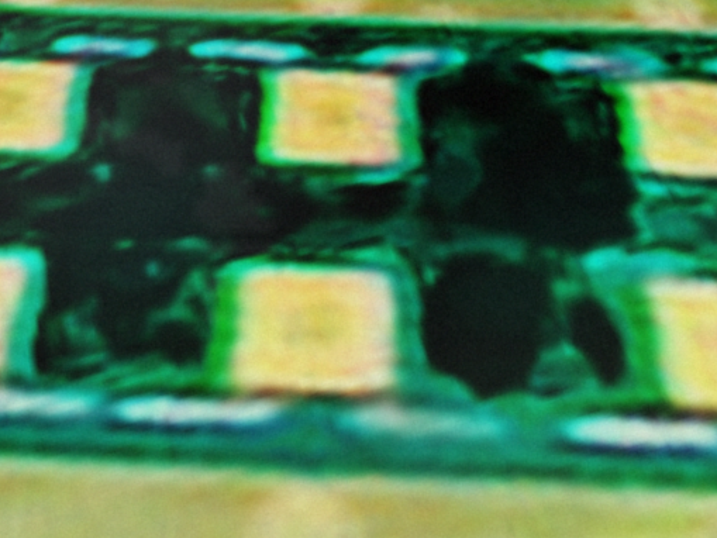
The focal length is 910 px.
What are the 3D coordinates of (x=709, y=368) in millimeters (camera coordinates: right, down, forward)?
(39, 11, 102)

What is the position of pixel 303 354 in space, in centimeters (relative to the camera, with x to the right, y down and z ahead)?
(-0.6, 0.9, 10.3)

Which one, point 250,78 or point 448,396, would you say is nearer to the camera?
point 448,396

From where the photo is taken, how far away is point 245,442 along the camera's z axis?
98 millimetres

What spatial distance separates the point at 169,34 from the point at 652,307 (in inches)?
2.90

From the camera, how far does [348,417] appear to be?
0.099m

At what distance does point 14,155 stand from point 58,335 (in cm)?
2.7

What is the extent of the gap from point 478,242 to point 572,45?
1.38 inches

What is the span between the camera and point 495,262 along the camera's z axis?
4.27 inches

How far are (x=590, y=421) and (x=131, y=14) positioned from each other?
3.25 inches

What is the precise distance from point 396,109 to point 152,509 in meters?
0.058

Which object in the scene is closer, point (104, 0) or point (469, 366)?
point (469, 366)

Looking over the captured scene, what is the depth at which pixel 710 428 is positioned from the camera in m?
0.099

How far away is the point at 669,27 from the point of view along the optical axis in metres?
0.126

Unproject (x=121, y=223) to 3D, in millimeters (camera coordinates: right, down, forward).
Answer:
(-29, -6, 111)

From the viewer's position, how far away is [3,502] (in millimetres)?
95

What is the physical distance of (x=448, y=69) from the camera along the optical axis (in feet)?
0.401

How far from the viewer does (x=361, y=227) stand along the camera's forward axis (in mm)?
111

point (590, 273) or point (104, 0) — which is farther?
point (104, 0)

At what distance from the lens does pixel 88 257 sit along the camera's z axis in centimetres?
10.9
